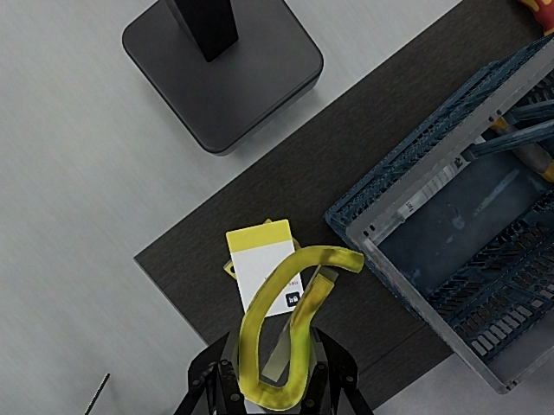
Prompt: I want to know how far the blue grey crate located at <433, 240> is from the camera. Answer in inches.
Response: 14.3 inches

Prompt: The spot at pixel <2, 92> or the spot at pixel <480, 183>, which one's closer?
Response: the spot at pixel <480, 183>

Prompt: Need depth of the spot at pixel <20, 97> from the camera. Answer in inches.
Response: 45.5 inches

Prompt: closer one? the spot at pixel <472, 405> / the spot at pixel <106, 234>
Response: the spot at pixel <472, 405>

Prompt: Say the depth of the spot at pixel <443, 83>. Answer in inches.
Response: 13.8 inches

